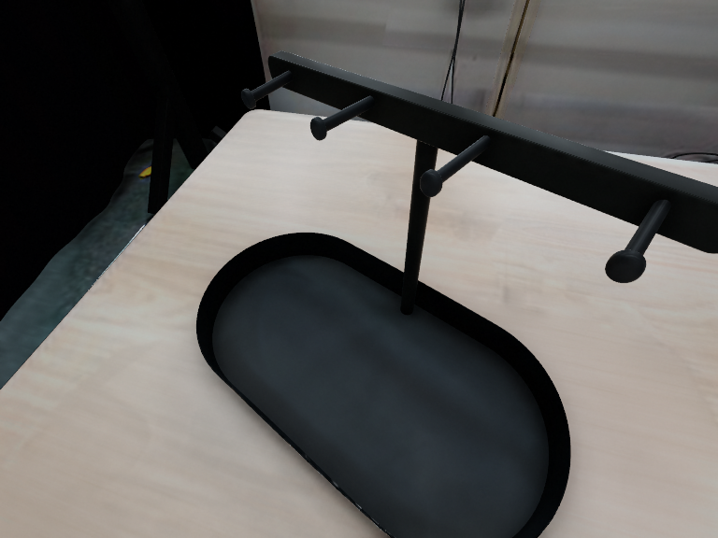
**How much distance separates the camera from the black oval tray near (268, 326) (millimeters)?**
307

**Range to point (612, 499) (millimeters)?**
225

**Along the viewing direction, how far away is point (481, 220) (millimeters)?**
381

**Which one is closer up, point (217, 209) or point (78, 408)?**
point (78, 408)

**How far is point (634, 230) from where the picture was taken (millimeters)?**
365

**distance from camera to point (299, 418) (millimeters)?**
259

